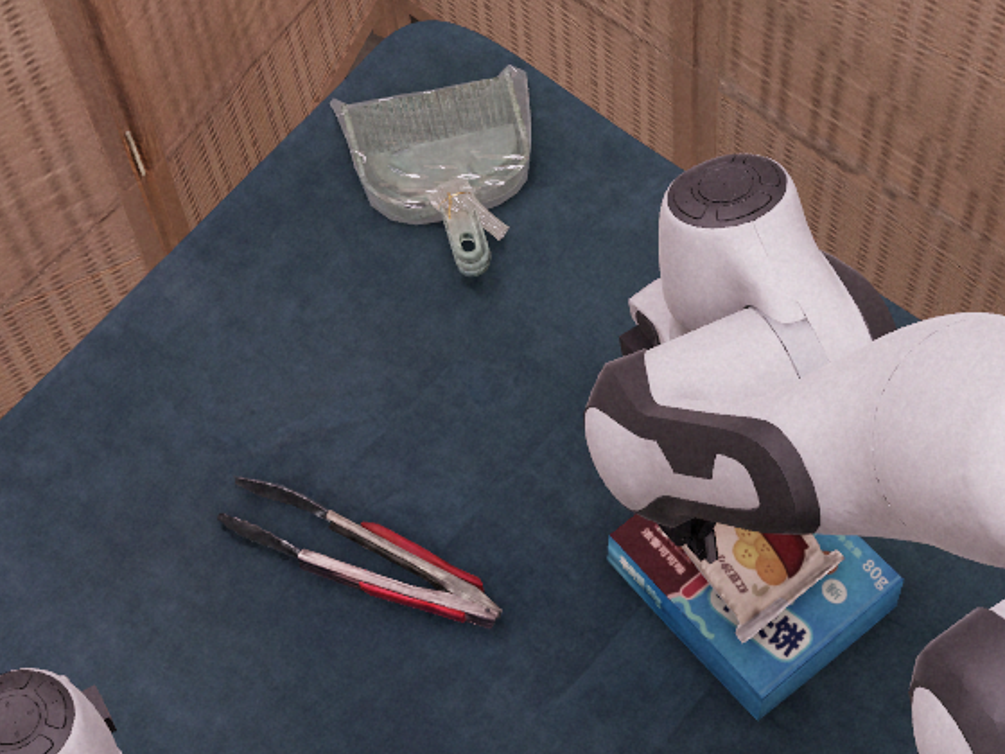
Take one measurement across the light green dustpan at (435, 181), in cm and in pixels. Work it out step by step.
Real size ≈ 13.4 cm
Endpoints: (366, 195), (529, 163)
Size in the image = √((529 − 366)² + (195 − 163)²) = 166 px
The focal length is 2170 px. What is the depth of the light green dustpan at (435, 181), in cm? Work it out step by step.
Depth = focal length × real size ÷ size in the image = 2170 × 13.4 ÷ 166 = 175.2 cm
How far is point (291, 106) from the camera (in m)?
2.573
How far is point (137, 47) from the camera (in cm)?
213.8
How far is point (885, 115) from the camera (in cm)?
215.9
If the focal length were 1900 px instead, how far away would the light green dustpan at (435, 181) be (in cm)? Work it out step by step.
Depth = focal length × real size ÷ size in the image = 1900 × 13.4 ÷ 166 = 153.4 cm
